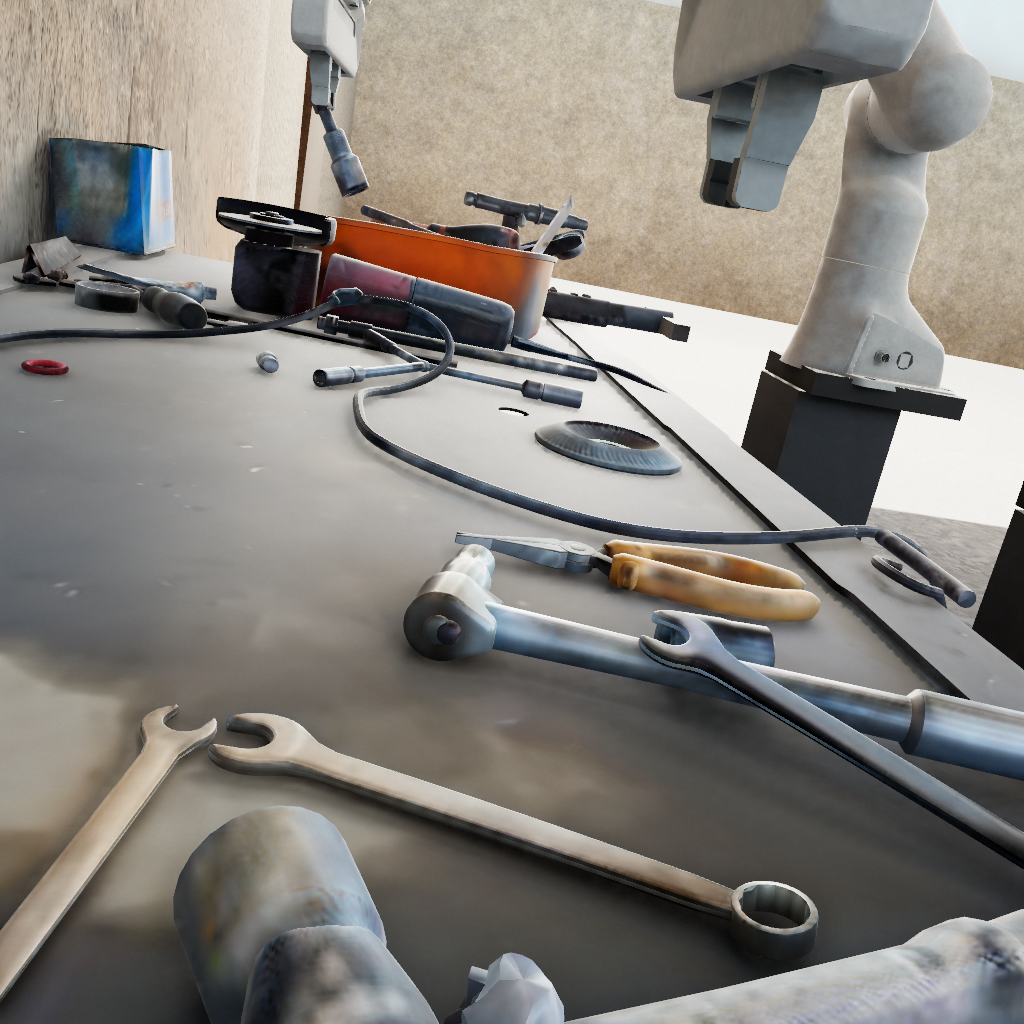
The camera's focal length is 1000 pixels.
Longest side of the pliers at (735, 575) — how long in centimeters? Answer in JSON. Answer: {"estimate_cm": 14.3}
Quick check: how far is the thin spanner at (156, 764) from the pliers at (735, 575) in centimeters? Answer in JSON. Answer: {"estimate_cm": 30.1}
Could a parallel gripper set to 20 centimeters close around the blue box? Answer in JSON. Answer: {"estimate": true}
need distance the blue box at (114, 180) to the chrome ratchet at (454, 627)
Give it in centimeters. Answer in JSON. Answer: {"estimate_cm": 105.6}
